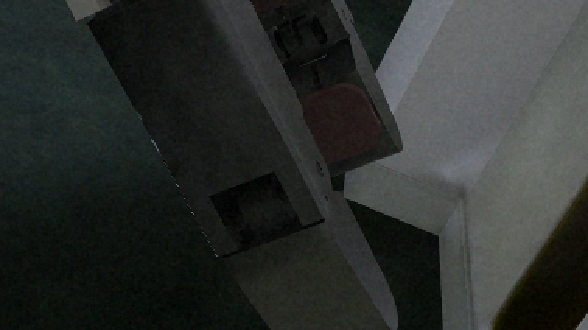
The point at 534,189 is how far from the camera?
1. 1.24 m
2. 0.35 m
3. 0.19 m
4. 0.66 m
1
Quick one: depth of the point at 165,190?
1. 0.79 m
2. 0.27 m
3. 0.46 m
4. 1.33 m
4
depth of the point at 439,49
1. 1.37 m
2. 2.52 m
1
